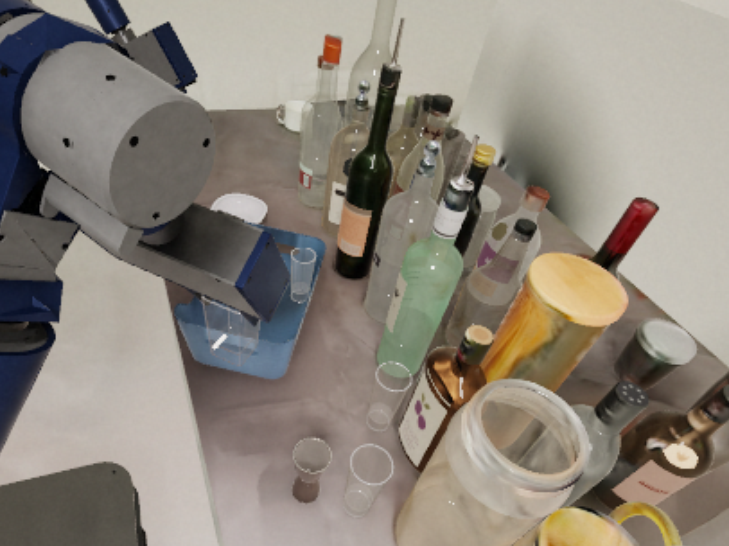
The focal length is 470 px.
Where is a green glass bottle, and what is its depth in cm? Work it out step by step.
Pixel: (424, 273)
Opposite edges: (398, 278), (452, 295)
Apparent size = √((452 − 398)² + (295 − 278)²) = 57 px
Actual size ≈ 7.0 cm
Distance = focal length × actual size / apparent size = 470 × 7.0 / 57 = 57.7 cm
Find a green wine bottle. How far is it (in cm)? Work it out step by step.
Pixel: (361, 214)
Opposite edges: (352, 279), (384, 95)
Apparent size = √((384 − 352)² + (279 − 95)²) = 187 px
Actual size ≈ 30.8 cm
Distance = focal length × actual size / apparent size = 470 × 30.8 / 187 = 77.4 cm
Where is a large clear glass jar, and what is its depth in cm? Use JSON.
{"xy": [485, 487], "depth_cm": 36.2}
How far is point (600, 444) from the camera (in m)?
0.46
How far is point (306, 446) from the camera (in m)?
0.53
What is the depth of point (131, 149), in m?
0.16
